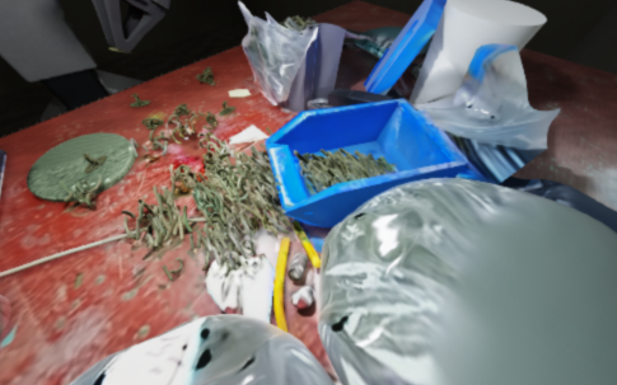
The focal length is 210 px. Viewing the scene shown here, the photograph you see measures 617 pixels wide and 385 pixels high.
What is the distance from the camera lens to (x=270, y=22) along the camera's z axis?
11.26 inches

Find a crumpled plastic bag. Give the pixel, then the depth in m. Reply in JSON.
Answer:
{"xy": [492, 83], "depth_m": 0.253}

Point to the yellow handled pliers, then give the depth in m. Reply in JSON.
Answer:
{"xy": [280, 320], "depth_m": 0.183}

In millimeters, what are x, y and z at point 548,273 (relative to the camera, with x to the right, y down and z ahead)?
(130, 44, 118)

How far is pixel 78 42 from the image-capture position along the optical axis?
22.76 inches

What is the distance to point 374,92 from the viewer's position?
316 mm

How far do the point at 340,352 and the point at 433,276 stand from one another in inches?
2.49

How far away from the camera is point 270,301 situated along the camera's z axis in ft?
0.636

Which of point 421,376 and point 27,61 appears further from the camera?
point 27,61

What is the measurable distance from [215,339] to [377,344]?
0.310ft

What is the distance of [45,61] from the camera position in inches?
22.18

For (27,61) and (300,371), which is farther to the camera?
(27,61)

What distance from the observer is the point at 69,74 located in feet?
2.027

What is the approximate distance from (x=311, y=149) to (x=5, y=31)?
0.811 metres

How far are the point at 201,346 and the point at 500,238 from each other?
7.40 inches

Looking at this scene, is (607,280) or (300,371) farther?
(607,280)

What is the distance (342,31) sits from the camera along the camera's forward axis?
0.297 meters

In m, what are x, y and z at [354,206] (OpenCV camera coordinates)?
(0.046, 0.013, 0.217)

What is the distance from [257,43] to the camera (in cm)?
31.8
